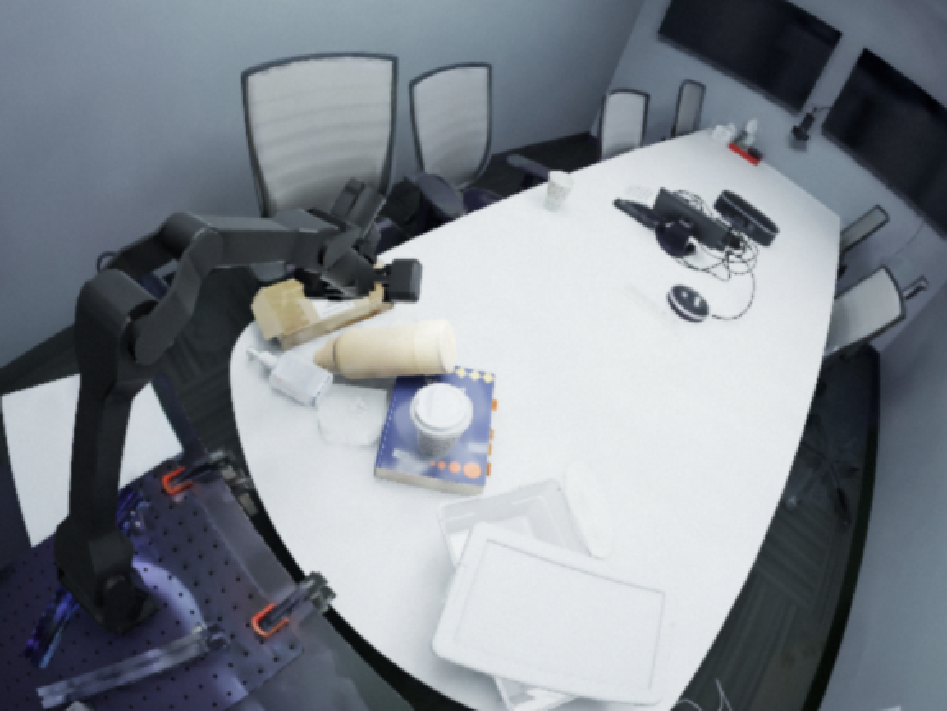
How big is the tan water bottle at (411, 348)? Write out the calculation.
Actual size ≈ 22.0 cm
Edges: (333, 355), (456, 345)
Apparent size = √((456 - 333)² + (355 - 345)²) = 123 px
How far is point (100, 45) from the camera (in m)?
0.782
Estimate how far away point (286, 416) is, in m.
0.725
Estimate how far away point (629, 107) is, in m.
2.009
